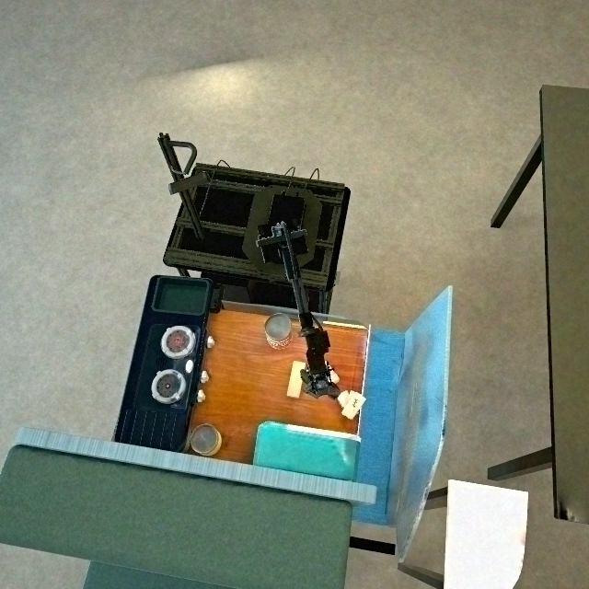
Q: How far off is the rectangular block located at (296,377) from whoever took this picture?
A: 1.31 m
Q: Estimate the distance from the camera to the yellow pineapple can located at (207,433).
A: 1.22 m
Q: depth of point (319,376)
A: 1.09 m
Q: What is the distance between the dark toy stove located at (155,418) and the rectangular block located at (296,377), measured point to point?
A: 0.35 m
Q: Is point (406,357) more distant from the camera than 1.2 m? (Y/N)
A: Y
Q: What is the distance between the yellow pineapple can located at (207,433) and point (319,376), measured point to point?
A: 0.33 m
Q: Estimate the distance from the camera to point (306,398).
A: 1.30 m
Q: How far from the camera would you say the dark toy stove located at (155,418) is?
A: 1.25 m
